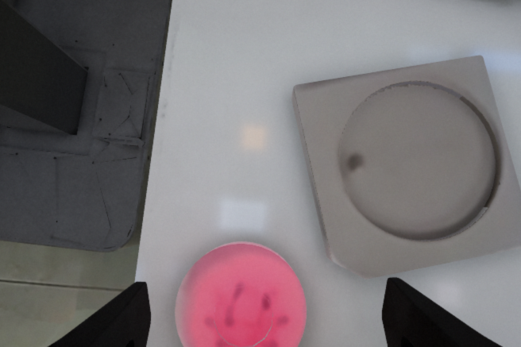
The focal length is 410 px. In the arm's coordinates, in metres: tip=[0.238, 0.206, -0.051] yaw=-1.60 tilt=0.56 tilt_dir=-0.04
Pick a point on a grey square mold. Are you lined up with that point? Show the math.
Grey square mold: pixel (431, 161)
Where the gripper would land: (263, 276)
Offset right in the image ≈ 0.067 m
Offset up in the image ≈ 0.044 m
Image right, in the arm's axes = (cos(yaw), sin(yaw)) = (cos(-1.60), sin(-1.60)) = (-0.029, -1.000)
Image up, in the arm's axes = (-sin(yaw), cos(yaw)) = (1.000, -0.029)
Move = offset right × image right + offset up × image up = 0.067 × (-0.029, -1.000) + 0.044 × (1.000, -0.029) = (0.042, -0.068) m
Goal = tip + move = (0.238, 0.206) + (0.042, -0.068) = (0.280, 0.138) m
Length of the move = √(0.042² + (-0.068)²) = 0.080 m
Lined up (within 0.02 m)? 0.080 ≥ 0.02, so no
